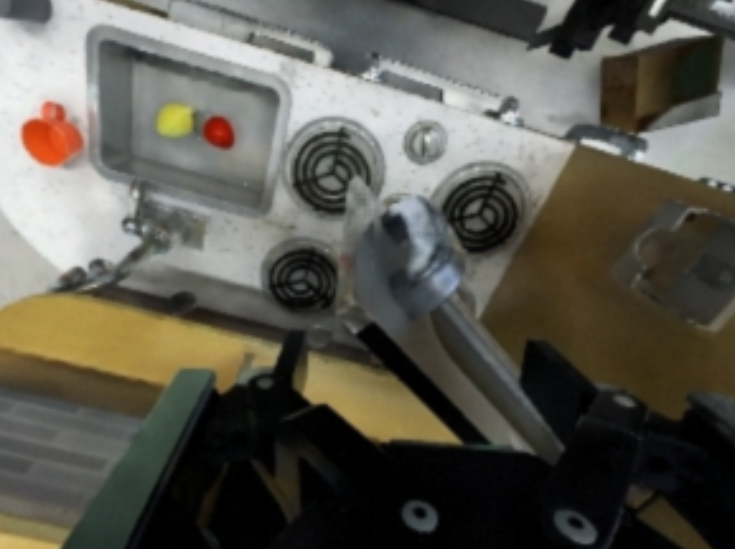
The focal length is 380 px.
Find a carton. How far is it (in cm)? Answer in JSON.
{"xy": [680, 85], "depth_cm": 79.6}
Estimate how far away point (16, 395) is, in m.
0.386
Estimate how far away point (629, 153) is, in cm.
44.3
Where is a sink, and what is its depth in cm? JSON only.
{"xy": [148, 69], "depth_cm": 52.7}
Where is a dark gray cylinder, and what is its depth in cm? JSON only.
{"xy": [19, 3], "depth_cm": 40.1}
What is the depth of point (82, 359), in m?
0.364
